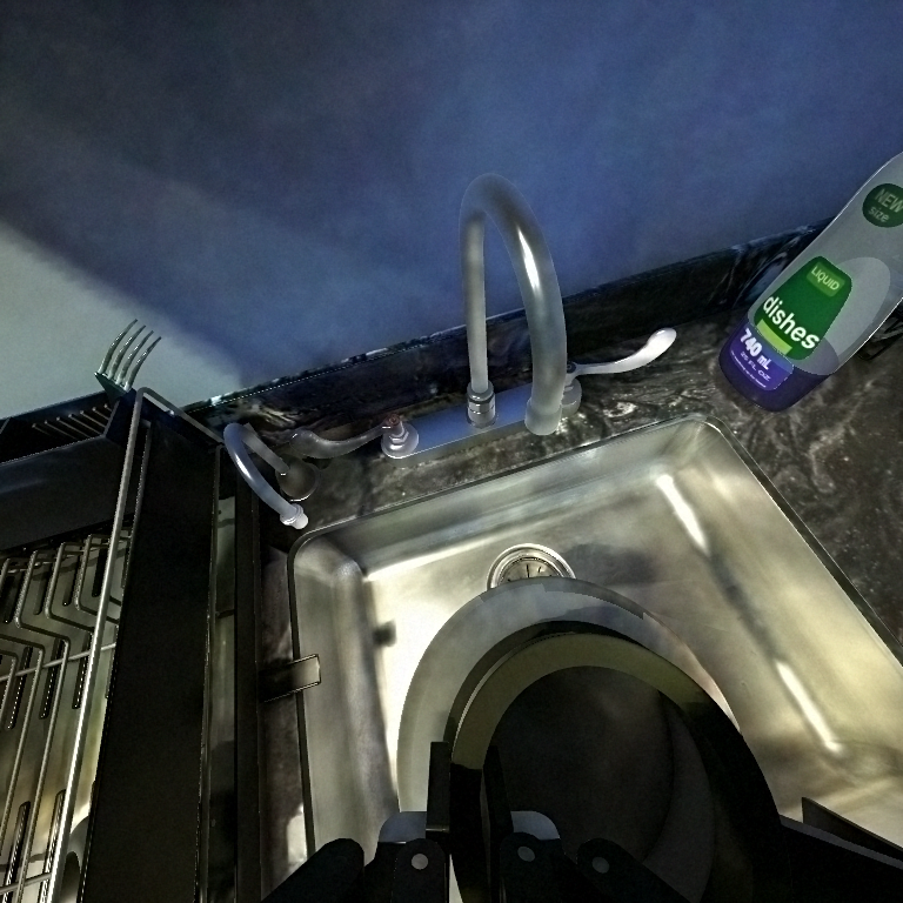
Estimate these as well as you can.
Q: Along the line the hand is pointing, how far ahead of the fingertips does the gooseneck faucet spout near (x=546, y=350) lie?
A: About 2.6 cm along the axis.
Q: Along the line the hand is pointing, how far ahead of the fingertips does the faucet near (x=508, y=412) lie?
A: About 29.4 cm along the axis.
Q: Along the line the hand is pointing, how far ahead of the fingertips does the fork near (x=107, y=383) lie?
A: About 13.8 cm along the axis.
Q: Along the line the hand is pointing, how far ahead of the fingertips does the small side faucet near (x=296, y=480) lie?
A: About 27.9 cm along the axis.
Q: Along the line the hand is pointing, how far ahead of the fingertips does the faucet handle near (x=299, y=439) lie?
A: About 20.7 cm along the axis.
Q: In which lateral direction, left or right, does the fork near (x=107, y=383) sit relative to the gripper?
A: Going by the photo, left.
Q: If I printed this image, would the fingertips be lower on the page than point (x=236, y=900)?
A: No.
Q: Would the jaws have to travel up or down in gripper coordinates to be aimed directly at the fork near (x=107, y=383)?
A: Go up.
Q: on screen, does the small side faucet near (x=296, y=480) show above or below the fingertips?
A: The small side faucet near (x=296, y=480) appears above the fingertips in the picture.
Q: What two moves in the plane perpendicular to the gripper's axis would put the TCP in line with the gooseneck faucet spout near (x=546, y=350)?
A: Move 4.1 cm right and 16.7 cm up.
